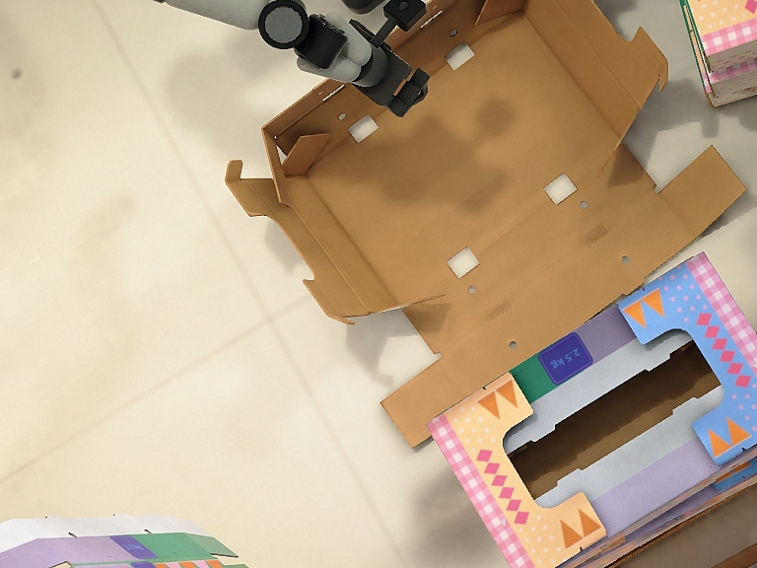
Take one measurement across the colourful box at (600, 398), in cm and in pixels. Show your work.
True span ≈ 25.8 cm
Endpoints: (562, 337), (669, 508)
Span in pixels = √((669 - 562)² + (508 - 337)²) = 202 px
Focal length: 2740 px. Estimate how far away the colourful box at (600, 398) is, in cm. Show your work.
Depth = focal length · true span / span in pixels = 2740 · 25.8 / 202 = 350.0 cm
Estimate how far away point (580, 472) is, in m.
3.481
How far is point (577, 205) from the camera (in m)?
3.858
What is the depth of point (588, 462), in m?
3.572
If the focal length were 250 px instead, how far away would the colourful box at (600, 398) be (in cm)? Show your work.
Depth = focal length · true span / span in pixels = 250 · 25.8 / 202 = 31.9 cm
